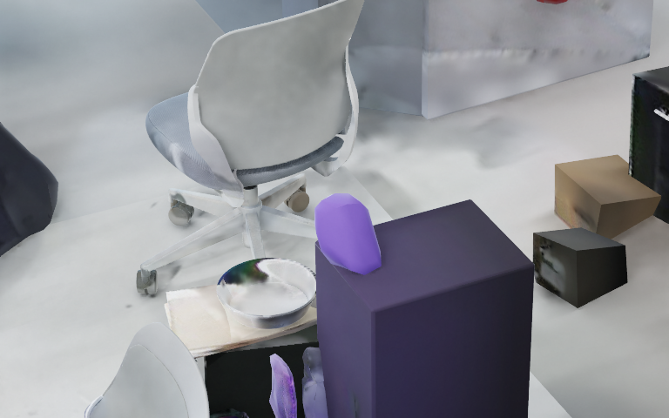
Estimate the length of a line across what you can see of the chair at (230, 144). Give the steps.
Physical size ≈ 52.5 cm
Endpoints: (150, 140), (351, 152)
Apparent size = sqrt((351 - 150)^2 + (152 - 140)^2) = 201 px
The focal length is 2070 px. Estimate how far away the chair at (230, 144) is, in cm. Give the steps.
Distance = focal length * physical size / apparent size = 2070 * 52.5 / 201 = 540.7 cm
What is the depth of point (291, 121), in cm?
524.3
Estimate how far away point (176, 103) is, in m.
5.53
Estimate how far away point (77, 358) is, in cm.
529.4
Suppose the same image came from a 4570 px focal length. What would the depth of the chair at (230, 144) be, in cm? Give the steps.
Distance = focal length * physical size / apparent size = 4570 * 52.5 / 201 = 1193.7 cm
